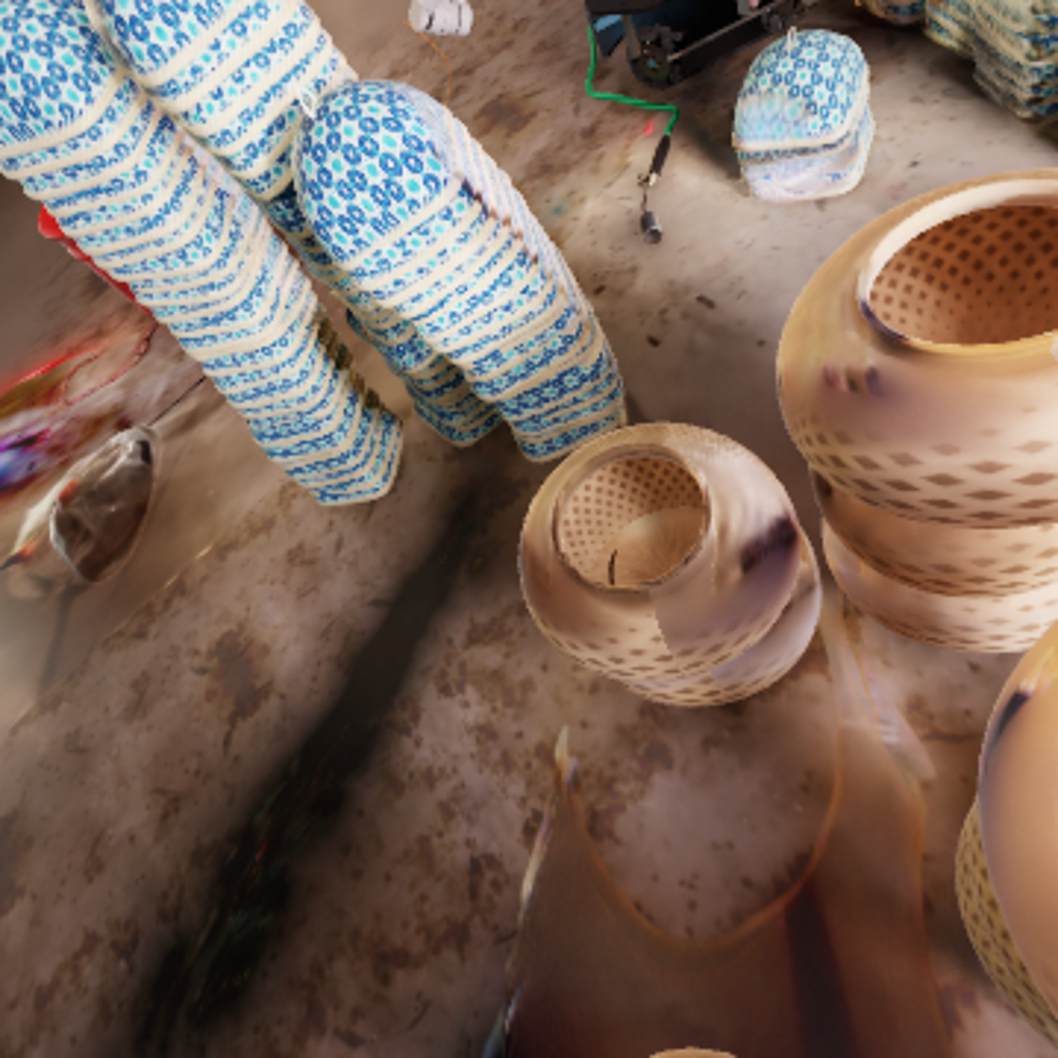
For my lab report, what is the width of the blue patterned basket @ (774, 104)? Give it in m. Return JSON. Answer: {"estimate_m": 0.20}
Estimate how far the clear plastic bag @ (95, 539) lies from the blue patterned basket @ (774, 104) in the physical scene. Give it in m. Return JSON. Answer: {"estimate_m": 1.85}
